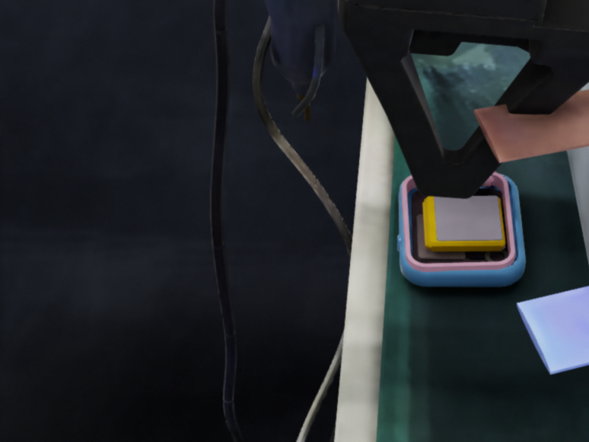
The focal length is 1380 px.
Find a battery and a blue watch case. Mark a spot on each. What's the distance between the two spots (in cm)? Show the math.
Battery: at (450, 230), depth ≈ 43.3 cm
Blue watch case: at (468, 277), depth ≈ 42.4 cm
Gap across the image ≈ 1.5 cm
Depth gap = 43.3 - 42.4 = 0.9 cm
Distance = √(gap across the image² + depth gap²) = √(1.5² + 0.9²) = 1.7 cm
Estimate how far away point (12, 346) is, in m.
1.372
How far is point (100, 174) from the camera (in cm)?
156.2
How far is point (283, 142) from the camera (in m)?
0.666
